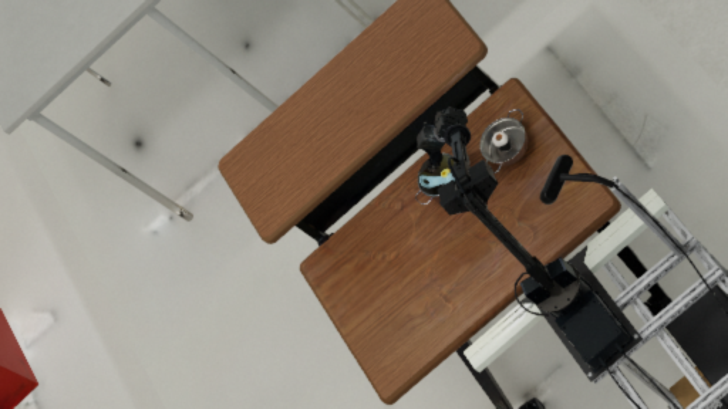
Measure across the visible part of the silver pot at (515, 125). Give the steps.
Actual size: about 10.1 cm
Edge pixels: (482, 155), (524, 130)
Size in pixels = sqrt((524 - 482)^2 + (155 - 130)^2) = 49 px
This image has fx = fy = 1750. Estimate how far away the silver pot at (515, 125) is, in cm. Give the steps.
Distance = focal length * actual size / size in pixels = 1750 * 10.1 / 49 = 360.7 cm
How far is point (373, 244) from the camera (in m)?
3.640
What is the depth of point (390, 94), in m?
3.607
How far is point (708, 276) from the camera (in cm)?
318.2
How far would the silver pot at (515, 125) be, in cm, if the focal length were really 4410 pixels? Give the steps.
Distance = focal length * actual size / size in pixels = 4410 * 10.1 / 49 = 909.0 cm
